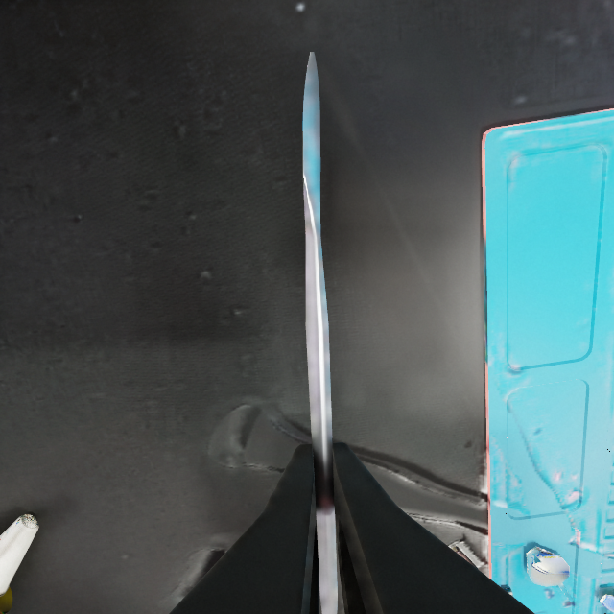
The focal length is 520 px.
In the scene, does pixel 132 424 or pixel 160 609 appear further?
pixel 160 609

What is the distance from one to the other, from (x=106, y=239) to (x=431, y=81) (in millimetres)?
90

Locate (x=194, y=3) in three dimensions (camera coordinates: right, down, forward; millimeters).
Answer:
(-25, -67, 115)

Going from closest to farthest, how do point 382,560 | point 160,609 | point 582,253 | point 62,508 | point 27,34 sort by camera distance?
point 382,560
point 27,34
point 582,253
point 62,508
point 160,609

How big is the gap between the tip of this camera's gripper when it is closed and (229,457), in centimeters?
5.9

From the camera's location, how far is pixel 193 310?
14.4cm

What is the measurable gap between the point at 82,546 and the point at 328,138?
15.7 cm

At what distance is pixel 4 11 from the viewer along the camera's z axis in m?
0.115

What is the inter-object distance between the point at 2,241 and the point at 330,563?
0.115m

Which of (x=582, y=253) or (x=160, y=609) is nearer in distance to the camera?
(x=582, y=253)

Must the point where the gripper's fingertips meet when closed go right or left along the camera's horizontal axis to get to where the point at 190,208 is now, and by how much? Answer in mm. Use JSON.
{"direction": "left", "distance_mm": 33}

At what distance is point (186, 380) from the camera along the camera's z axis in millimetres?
153

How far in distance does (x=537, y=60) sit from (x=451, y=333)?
0.072 meters

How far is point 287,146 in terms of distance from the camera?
127 mm

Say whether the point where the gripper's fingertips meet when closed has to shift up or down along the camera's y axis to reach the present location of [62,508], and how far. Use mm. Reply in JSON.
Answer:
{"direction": "down", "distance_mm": 32}

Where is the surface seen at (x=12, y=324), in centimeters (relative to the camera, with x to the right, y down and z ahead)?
(-8.2, 0.5, 14.4)

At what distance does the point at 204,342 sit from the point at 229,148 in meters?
0.055

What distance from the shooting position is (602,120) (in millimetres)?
125

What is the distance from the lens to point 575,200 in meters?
0.133

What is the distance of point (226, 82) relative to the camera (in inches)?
4.78

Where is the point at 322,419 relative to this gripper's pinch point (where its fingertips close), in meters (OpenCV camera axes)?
(0.000, -0.013, -0.011)

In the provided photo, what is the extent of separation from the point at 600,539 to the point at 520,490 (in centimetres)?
3.9

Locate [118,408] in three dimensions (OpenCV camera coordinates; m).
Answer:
(-0.057, 0.031, 0.156)

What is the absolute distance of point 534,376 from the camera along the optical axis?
153 mm

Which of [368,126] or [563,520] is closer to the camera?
[368,126]

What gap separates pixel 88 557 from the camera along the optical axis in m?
0.180

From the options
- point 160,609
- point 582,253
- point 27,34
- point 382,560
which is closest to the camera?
point 382,560
